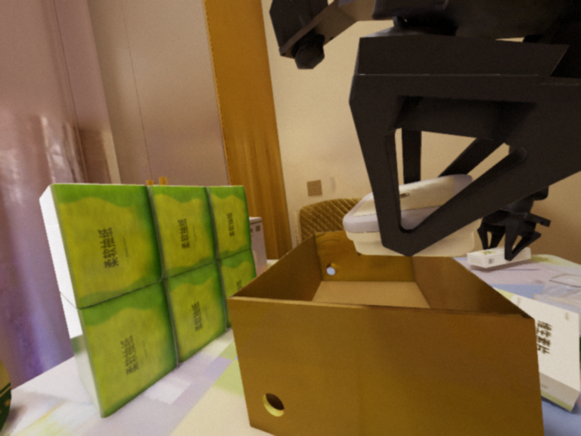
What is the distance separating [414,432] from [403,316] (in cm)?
8.4

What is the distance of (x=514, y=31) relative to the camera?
9.1cm

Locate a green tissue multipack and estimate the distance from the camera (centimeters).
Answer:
[146,260], 24.6 centimeters

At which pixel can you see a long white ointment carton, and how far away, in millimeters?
(492,259), 422 millimeters

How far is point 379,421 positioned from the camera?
14.2 cm

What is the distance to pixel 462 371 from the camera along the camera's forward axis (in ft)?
0.39

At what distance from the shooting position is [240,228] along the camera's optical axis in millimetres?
371

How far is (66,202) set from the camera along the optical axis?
7.62 inches

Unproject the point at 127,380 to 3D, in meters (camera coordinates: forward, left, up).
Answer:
(0.227, 0.191, -0.190)

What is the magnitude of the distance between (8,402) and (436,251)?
1.468 feet

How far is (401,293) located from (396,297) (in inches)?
0.74

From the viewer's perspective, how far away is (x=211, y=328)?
316mm

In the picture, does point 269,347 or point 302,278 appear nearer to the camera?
point 269,347

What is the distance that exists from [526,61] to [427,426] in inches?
7.90

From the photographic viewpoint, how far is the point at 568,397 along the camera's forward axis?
0.538 ft

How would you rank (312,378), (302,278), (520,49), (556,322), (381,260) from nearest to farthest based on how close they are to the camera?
(520,49) < (312,378) < (556,322) < (302,278) < (381,260)

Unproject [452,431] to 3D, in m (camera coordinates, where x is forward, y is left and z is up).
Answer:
(0.126, -0.105, -0.139)

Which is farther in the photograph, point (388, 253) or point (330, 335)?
point (330, 335)

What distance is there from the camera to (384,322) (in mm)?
133
